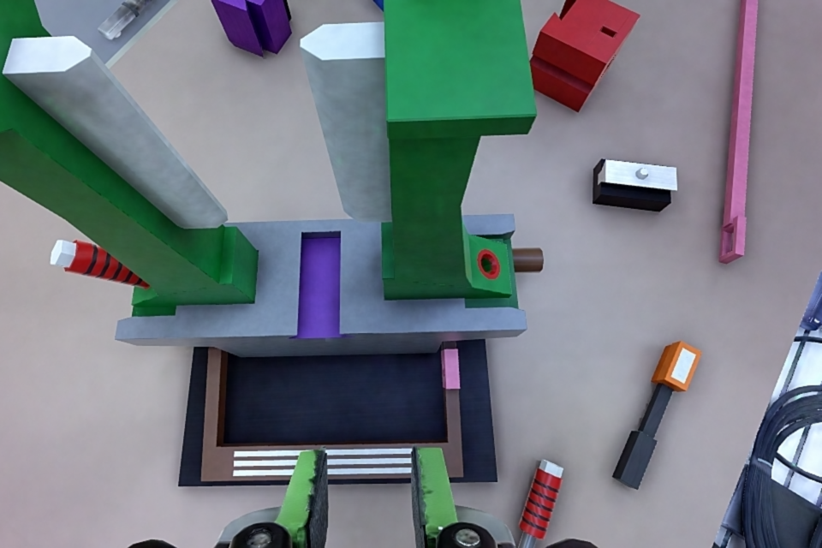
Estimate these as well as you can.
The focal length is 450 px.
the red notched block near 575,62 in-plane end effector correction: right 152mm; up 202mm
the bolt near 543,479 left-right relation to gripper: right
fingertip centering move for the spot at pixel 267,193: left 92mm; up 103mm
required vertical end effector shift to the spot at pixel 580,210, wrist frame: up 89mm
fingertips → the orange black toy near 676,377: 257mm
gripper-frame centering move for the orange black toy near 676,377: right 198mm; down 24mm
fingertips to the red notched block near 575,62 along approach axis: 234mm
